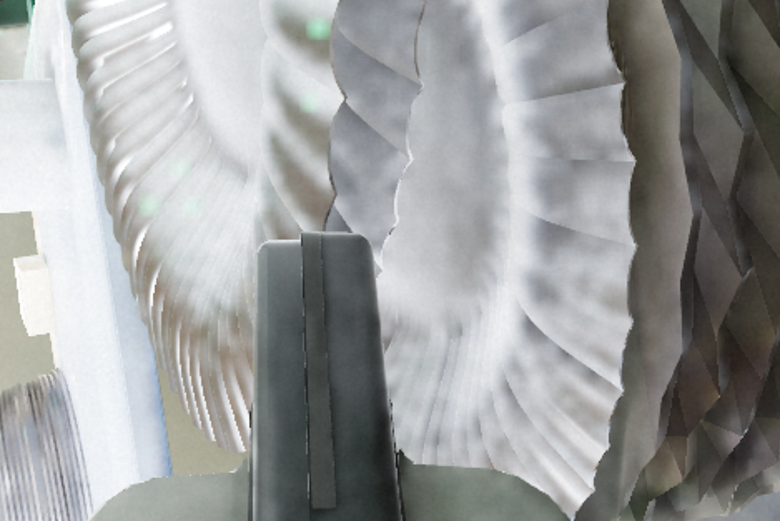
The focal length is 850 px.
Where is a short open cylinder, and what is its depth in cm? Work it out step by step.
Pixel: (34, 135)
Endpoints: (16, 80), (33, 211)
Size in pixels = √((33 - 16)² + (211 - 80)²) = 132 px
Real size ≈ 7.7 cm
Depth = focal length × real size / size in pixels = 850 × 7.7 / 132 = 49.6 cm
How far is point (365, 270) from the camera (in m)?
0.08
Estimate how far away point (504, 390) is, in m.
0.15
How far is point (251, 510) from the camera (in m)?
0.06
